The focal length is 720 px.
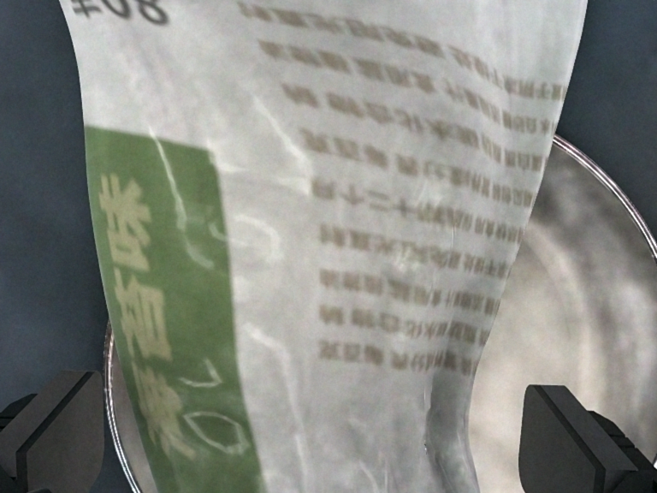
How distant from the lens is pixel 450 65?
0.126m

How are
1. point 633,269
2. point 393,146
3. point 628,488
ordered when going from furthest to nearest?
1. point 633,269
2. point 393,146
3. point 628,488

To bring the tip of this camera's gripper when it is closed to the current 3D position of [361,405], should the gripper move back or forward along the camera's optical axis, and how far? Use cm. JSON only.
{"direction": "back", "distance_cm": 2.9}

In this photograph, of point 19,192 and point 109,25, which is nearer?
point 109,25

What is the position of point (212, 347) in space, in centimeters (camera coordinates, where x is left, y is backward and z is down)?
(1.9, -12.0, 1.7)

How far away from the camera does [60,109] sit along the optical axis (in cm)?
16.5

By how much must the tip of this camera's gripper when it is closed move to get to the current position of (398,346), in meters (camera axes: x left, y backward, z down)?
(-0.015, 0.027, -0.017)

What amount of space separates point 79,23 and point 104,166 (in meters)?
0.026

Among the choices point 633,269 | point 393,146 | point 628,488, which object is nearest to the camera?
point 628,488

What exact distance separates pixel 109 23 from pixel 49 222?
0.065m

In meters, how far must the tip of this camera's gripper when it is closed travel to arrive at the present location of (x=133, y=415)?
0.048

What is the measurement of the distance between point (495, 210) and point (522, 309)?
1.71 inches

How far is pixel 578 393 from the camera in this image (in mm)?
180

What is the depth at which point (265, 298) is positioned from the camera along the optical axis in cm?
11.8

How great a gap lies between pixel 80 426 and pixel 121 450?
0.040 m

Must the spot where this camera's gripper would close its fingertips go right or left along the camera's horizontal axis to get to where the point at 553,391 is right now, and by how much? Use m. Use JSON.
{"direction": "right", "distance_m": 0.046}

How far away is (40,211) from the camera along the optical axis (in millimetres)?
170

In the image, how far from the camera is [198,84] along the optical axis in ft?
0.400

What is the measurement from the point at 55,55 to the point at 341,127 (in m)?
0.082

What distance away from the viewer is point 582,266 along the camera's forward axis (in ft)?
0.564

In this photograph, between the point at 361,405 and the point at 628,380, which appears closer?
the point at 361,405

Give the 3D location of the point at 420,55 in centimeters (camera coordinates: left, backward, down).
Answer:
(-1.6, -12.4, -3.3)

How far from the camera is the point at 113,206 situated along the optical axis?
12.6 centimetres

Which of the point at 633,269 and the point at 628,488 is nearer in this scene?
the point at 628,488

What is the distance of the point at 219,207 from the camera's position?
0.391 ft

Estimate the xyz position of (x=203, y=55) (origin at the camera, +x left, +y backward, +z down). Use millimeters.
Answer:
(21, -121, -32)

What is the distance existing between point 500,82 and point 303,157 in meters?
0.049
